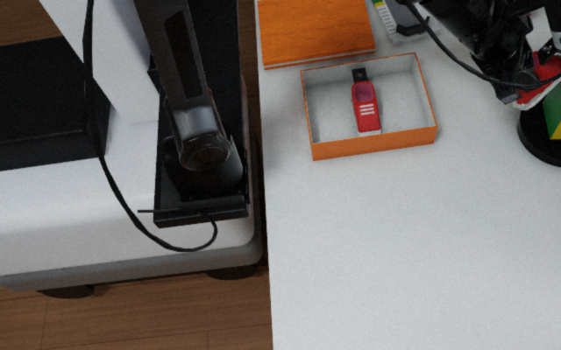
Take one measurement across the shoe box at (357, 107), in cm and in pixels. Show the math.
Real span ≈ 19.4 cm
Opposite edges: (305, 115), (429, 97)
Span in pixels = √((429 − 305)² + (115 − 97)²) = 125 px
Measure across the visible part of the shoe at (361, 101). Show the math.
Real span ≈ 3.9 cm
Opposite edges: (351, 103), (376, 99)
Span in pixels = √((376 − 351)² + (103 − 99)²) = 25 px
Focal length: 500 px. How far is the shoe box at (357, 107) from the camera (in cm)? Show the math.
Distance = focal length × real span / span in pixels = 500 × 19.4 / 125 = 77.6 cm
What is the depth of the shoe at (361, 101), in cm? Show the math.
Distance = focal length × real span / span in pixels = 500 × 3.9 / 25 = 78.0 cm
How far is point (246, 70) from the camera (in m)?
1.879
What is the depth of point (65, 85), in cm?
97.4
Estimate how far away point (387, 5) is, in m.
0.908
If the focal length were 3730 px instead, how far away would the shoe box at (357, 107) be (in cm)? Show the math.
Distance = focal length × real span / span in pixels = 3730 × 19.4 / 125 = 578.9 cm
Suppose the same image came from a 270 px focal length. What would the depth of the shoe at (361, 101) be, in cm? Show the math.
Distance = focal length × real span / span in pixels = 270 × 3.9 / 25 = 42.1 cm
